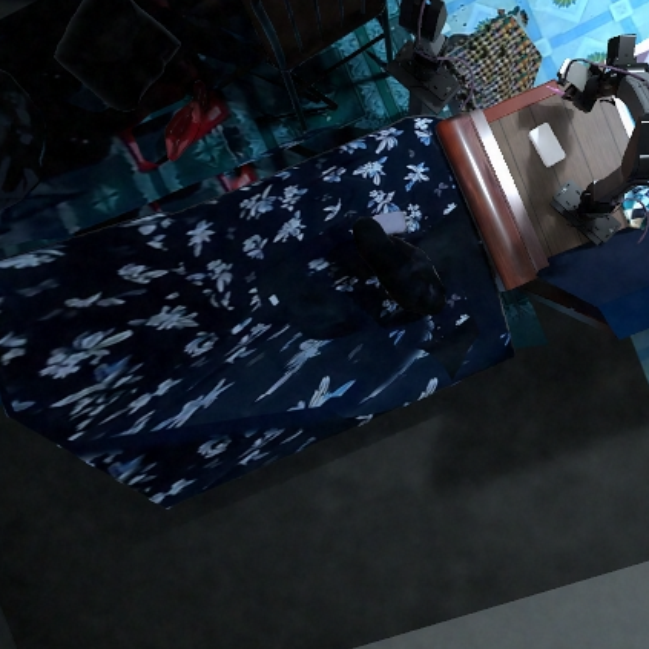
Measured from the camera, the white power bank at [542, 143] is 1.5m away.
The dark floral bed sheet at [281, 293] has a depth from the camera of 1.6m.
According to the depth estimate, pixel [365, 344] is 1.6m from the camera.
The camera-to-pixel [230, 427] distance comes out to 1.7m.
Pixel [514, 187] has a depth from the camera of 1.5m.
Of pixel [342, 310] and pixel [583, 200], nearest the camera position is pixel [583, 200].
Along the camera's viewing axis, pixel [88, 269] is 1.7m out.
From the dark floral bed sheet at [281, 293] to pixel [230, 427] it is 0.5m.
